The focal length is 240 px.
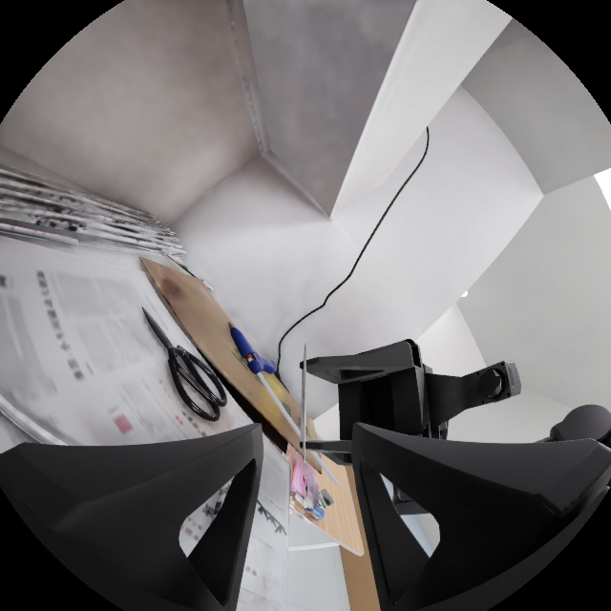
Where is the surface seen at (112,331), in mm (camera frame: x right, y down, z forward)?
(-185, 25, 183)

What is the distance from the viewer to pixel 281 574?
4.82 inches

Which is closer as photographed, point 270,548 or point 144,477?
point 144,477

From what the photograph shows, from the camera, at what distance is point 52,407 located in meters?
0.08

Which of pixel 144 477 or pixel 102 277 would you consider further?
pixel 102 277

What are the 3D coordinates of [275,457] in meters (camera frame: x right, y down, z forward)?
(-0.043, 0.217, 0.300)

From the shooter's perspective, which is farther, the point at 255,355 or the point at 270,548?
the point at 255,355

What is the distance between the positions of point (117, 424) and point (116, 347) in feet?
0.26

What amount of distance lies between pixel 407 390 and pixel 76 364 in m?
0.25

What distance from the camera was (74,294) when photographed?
154 millimetres

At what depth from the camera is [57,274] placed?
14.0cm

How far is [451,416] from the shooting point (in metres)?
0.14

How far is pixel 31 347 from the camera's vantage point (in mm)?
87

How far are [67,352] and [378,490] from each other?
21.3 cm

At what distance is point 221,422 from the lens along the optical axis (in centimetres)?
25.5

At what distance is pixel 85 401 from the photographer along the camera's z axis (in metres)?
0.11

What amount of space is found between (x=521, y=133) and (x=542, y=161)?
12.7 cm

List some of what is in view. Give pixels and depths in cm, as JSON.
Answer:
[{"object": "black scissors", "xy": [194, 382], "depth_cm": 24.9}, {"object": "thin tube", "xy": [78, 221], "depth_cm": 18.3}, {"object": "blue hot glue gun", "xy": [264, 365], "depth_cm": 45.5}]
